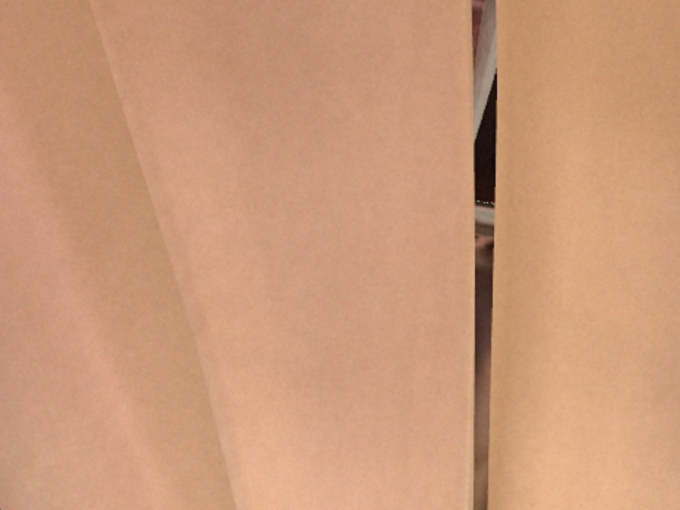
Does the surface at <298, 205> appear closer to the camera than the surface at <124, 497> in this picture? yes
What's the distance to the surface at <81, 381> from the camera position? 66 mm
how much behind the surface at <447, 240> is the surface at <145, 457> 26 mm
